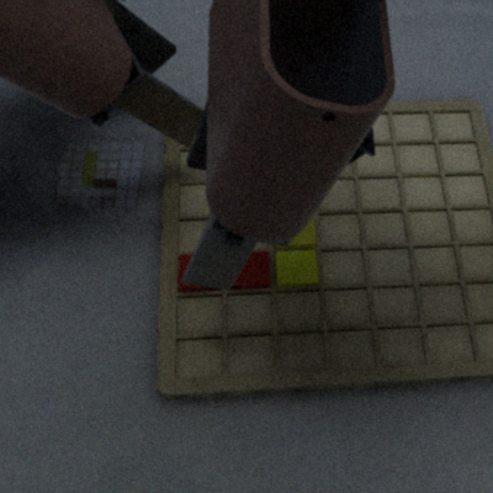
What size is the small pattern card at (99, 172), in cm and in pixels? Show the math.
Real span ~ 5.4 cm
Edges: (59, 171), (141, 175)
Span in the image = sqrt((141 - 59)**2 + (175 - 171)**2) = 82 px
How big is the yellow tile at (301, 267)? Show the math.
Real span ~ 2.5 cm
Edges: (276, 269), (316, 267)
Span in the image = sqrt((316 - 276)**2 + (269 - 267)**2) = 40 px
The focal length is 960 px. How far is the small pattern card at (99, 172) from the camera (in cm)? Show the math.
Distance = focal length * real span / span in the image = 960 * 5.4 / 82 = 63.2 cm
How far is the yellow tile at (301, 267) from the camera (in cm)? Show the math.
Distance = focal length * real span / span in the image = 960 * 2.5 / 40 = 60.0 cm
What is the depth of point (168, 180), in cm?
63.4
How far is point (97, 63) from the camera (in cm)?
48.4
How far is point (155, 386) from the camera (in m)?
0.555
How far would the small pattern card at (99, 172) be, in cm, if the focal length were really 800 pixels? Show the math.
Distance = focal length * real span / span in the image = 800 * 5.4 / 82 = 52.7 cm
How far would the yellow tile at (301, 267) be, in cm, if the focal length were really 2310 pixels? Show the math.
Distance = focal length * real span / span in the image = 2310 * 2.5 / 40 = 144.4 cm
